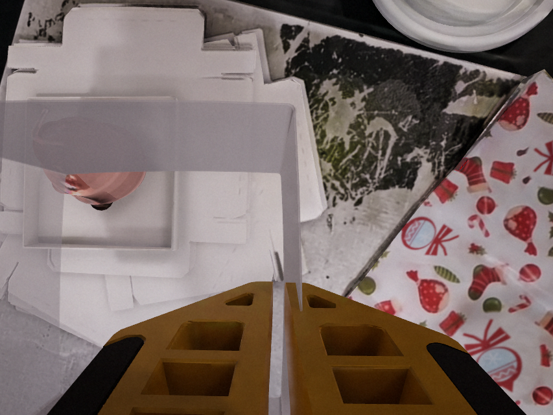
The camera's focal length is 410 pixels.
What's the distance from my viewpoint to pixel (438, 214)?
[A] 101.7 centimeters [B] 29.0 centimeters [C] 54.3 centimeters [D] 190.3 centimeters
B
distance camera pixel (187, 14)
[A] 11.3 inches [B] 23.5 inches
A
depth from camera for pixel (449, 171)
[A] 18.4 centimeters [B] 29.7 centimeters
B
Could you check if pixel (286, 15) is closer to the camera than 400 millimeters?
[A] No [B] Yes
B
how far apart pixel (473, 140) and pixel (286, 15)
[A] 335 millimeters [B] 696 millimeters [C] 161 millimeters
C
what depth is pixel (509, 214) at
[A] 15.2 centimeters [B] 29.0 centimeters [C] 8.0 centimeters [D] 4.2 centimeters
B
